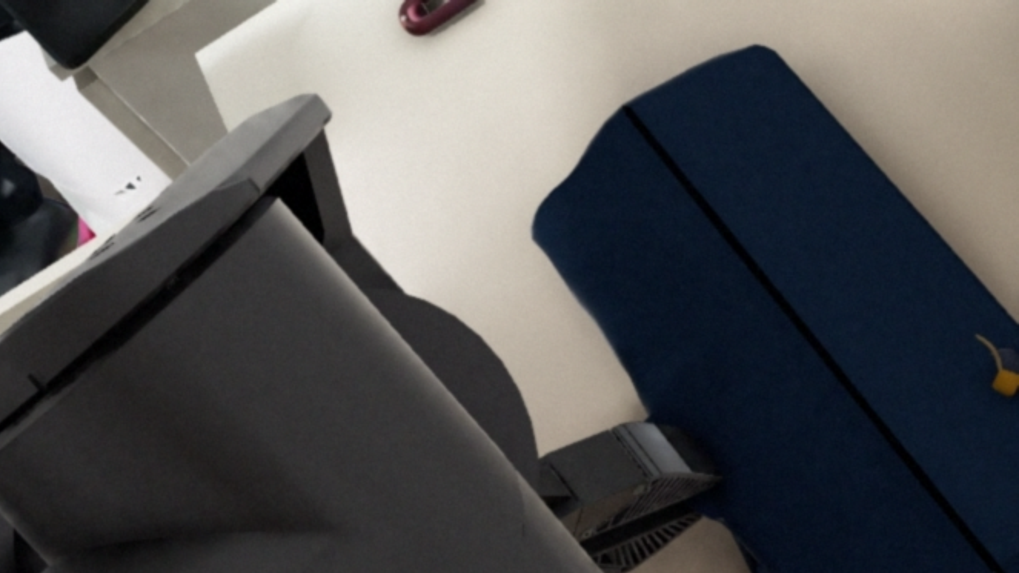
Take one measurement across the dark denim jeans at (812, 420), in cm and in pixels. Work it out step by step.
Real size ≈ 14.0 cm
Endpoints: (693, 508), (989, 291)
Size in the image = √((989 − 693)² + (508 − 291)²) = 367 px
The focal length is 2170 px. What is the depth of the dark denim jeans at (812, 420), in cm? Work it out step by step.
Depth = focal length × real size ÷ size in the image = 2170 × 14.0 ÷ 367 = 82.8 cm
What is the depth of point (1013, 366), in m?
0.80
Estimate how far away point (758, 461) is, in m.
0.82
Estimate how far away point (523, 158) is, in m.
0.98
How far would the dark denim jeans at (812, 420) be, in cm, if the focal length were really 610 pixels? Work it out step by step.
Depth = focal length × real size ÷ size in the image = 610 × 14.0 ÷ 367 = 23.3 cm
